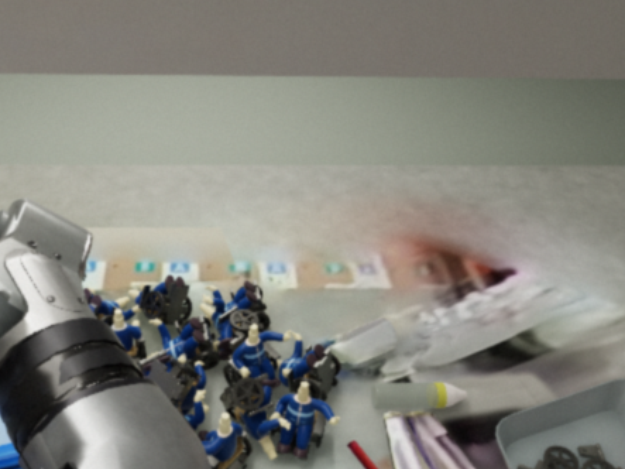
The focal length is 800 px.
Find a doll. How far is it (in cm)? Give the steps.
Position in the image: (298, 366)
Edge pixels: (286, 359), (337, 384)
Apparent size = √((337 - 286)² + (384 - 359)²) = 57 px
Actual size ≈ 4.8 cm
Distance = focal length · actual size / apparent size = 800 · 4.8 / 57 = 67.4 cm
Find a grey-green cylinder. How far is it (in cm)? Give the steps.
Position in the image: (384, 396)
Edge pixels: (371, 396), (466, 396)
Apparent size = 466 - 371 = 95 px
Actual size ≈ 8.1 cm
Distance = focal length · actual size / apparent size = 800 · 8.1 / 95 = 68.2 cm
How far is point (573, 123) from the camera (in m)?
1.059
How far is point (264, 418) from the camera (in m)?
0.630
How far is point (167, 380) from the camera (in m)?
0.623
